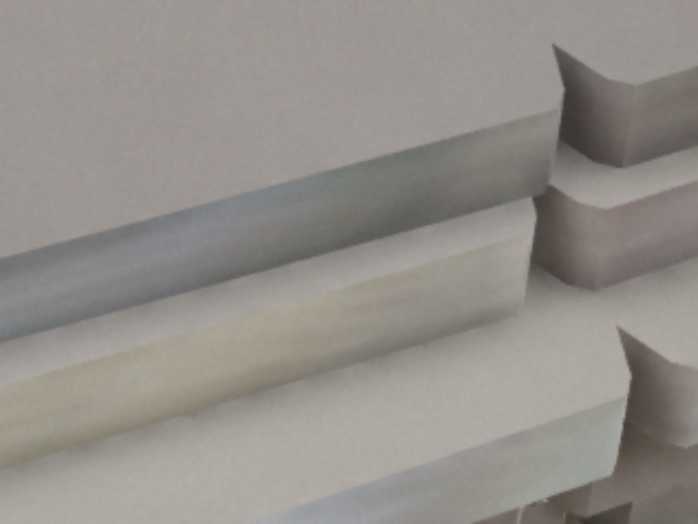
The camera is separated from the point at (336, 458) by 29.3 inches.
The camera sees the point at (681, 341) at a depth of 30.3 inches.
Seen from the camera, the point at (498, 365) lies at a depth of 30.0 inches.
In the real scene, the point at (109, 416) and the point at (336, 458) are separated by 1.3 inches, point to point.
